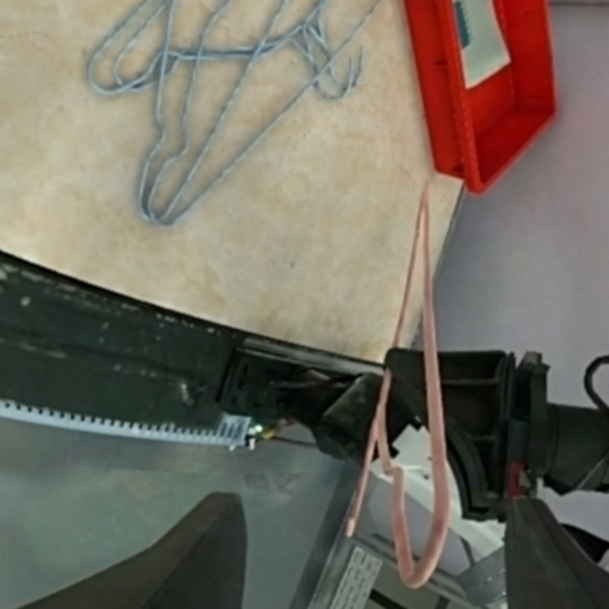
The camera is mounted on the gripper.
Q: Straight-line distance, the pink hanger at (440, 477) to the surface at (294, 75), in meters? Leave out the unit.
A: 0.476
Q: Along the viewing direction, how far away is the pink hanger at (440, 477), in meters? Leave out the unit.
A: 0.139
Q: Compare the depth of the surface at (143, 49) and the surface at (173, 280); which is closer to the camera?
A: surface at (143, 49)
Q: the depth at the surface at (463, 120), in meters? Leave out the unit.
A: 0.621
Q: Measure the straight-line distance from the surface at (463, 120) to the surface at (329, 161). Answer in meters. Leave out the unit.
A: 0.181
Q: Estimate how far from the lens the surface at (329, 161) is. Answer in meters. Leave out the unit.
A: 0.595
Q: Please tell me the depth of the surface at (294, 75) as seen from the camera. Answer in meters. Leave out the unit.
A: 0.523
Q: Quick one: depth of the surface at (385, 308), in meters? Leave out the unit.
A: 0.750
